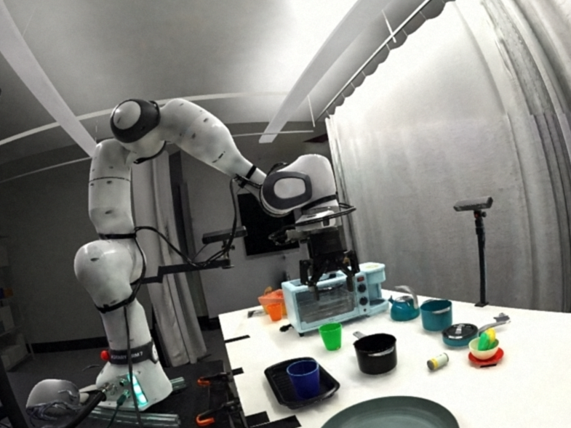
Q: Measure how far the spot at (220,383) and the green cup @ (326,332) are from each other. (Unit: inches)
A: 14.6
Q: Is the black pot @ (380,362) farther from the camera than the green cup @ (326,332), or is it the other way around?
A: green cup
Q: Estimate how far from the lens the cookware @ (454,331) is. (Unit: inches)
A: 25.6
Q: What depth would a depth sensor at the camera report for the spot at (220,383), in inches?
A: 27.2
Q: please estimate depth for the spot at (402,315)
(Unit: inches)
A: 36.0
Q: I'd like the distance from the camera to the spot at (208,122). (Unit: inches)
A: 23.3
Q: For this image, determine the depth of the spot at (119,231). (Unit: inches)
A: 23.2
